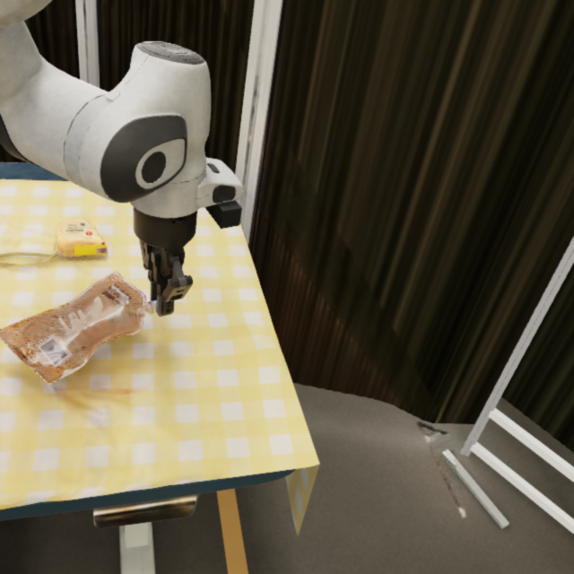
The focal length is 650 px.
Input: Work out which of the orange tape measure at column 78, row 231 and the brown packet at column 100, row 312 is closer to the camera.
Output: Of the orange tape measure at column 78, row 231 and the brown packet at column 100, row 312, the one in front from the camera's view is the brown packet.
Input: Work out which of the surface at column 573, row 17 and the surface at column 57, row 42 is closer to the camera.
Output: Of the surface at column 573, row 17 and the surface at column 57, row 42, the one in front from the camera's view is the surface at column 573, row 17.
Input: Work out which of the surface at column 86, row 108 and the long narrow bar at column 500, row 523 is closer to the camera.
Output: Of the surface at column 86, row 108 and the long narrow bar at column 500, row 523, the one in front from the camera's view is the surface at column 86, row 108.
